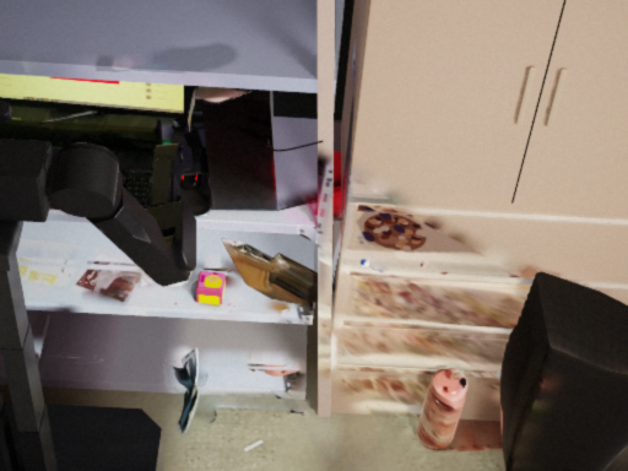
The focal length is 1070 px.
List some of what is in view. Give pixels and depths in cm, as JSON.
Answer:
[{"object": "flat brownish-red rectangle", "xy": [108, 276], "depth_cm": 299.3}, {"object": "crumpled dark teal strip", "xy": [190, 406], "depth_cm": 312.7}, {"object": "pink cylindrical container", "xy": [440, 400], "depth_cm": 302.6}]

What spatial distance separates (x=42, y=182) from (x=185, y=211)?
18.11 inches

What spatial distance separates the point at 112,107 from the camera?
2857 millimetres

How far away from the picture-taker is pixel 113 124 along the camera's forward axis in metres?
2.819

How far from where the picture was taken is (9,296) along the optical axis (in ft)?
6.912

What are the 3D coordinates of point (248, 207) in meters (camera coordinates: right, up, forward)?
(-0.167, 0.070, 2.729)

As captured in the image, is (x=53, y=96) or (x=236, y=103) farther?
(x=53, y=96)

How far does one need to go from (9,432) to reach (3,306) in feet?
1.712

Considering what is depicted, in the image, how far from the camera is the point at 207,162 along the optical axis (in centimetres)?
260.9

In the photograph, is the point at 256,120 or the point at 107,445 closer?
the point at 256,120

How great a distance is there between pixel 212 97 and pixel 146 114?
477mm

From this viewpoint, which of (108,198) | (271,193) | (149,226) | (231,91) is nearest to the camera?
(108,198)

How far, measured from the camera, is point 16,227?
2.076 m

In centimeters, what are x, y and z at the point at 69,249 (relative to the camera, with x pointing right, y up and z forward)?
(-69.9, -4.0, 305.9)

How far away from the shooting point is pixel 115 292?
9.683 ft

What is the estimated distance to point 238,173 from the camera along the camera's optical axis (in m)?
2.638

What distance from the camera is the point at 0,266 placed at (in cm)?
203.4

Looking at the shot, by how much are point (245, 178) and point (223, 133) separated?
158mm
